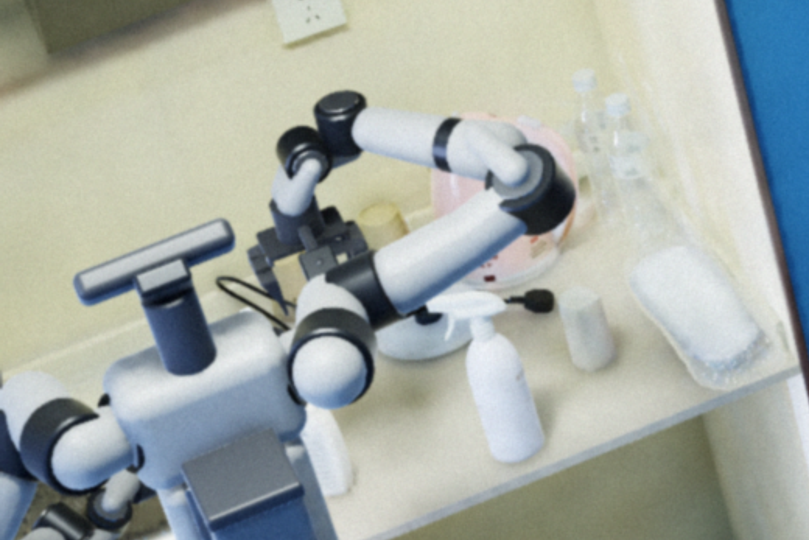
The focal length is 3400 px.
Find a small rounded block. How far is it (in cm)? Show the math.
Pixel: (588, 352)
Edge pixels: (574, 286), (598, 370)
Size in pixels = √((598 − 574)² + (370 − 286)²) = 87 px
Physical size ≈ 11.2 cm
Distance = focal length × physical size ÷ size in pixels = 3400 × 11.2 ÷ 87 = 437.7 cm
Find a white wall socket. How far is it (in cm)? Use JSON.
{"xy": [305, 16], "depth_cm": 449.5}
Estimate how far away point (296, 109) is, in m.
4.58
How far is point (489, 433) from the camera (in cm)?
423.3
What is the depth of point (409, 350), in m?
4.48
